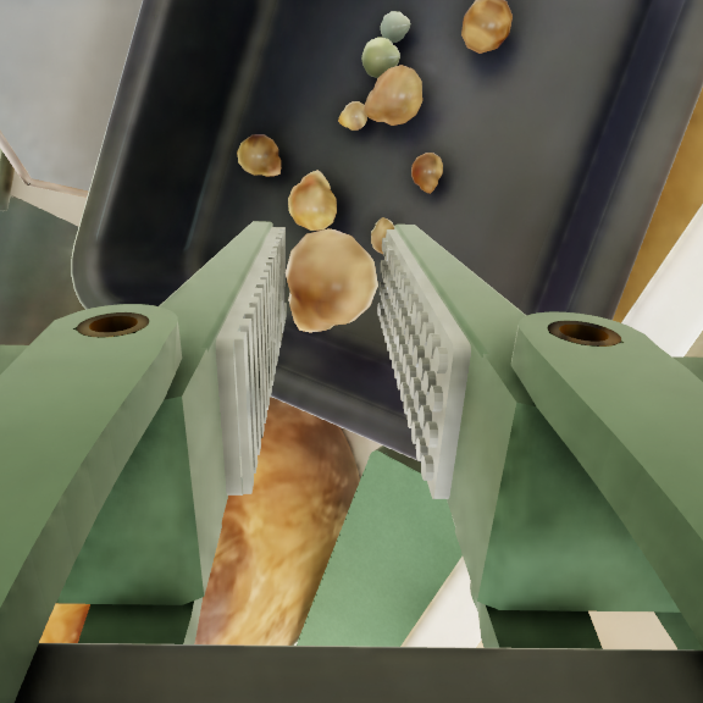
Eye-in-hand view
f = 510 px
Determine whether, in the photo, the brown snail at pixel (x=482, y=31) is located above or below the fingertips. Above.
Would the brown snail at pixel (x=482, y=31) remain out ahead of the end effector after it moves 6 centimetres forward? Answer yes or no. Yes.
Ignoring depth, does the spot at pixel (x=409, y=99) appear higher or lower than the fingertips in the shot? Higher.
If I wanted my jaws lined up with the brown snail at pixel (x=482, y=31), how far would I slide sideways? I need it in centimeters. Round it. Right: 7 centimetres.
